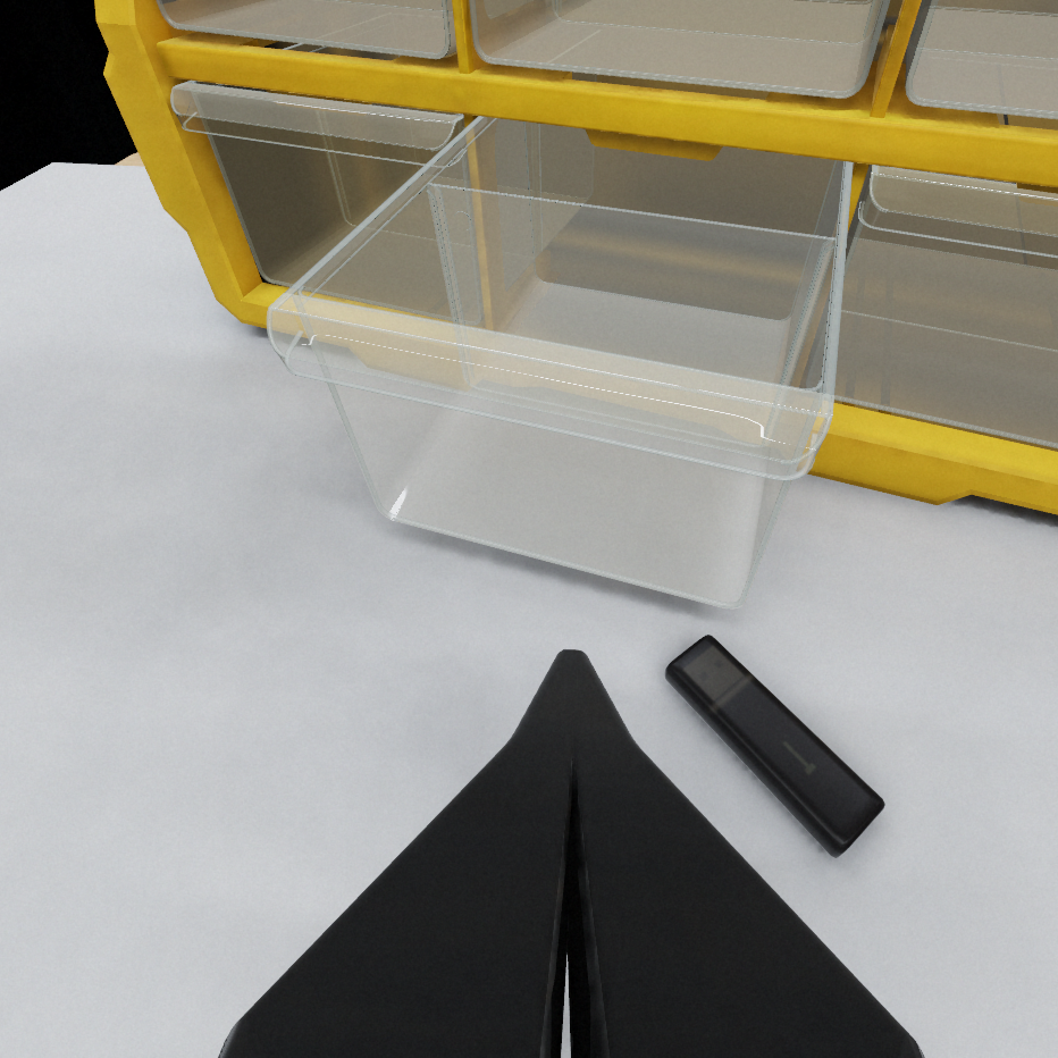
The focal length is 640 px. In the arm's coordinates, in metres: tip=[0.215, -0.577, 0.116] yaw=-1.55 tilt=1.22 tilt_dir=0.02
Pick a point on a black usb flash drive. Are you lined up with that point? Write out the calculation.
Black usb flash drive: at (725, 688)
Spot straight below the gripper: (570, 803)
Offset right in the image ≈ 0.042 m
Offset up in the image ≈ 0.027 m
Image right, in the arm's axes = (cos(yaw), sin(yaw)) = (cos(-1.55), sin(-1.55)) = (0.021, -1.000)
Image up, in the arm's axes = (-sin(yaw), cos(yaw)) = (1.000, 0.021)
Move = offset right × image right + offset up × image up = 0.042 × (0.021, -1.000) + 0.027 × (1.000, 0.021) = (0.028, -0.041) m
Target = tip + move = (0.215, -0.577) + (0.028, -0.041) = (0.243, -0.618) m
Length of the move = √(0.028² + (-0.041)²) = 0.050 m
Lined up (within 0.02 m)? 0.050 ≥ 0.02, so no
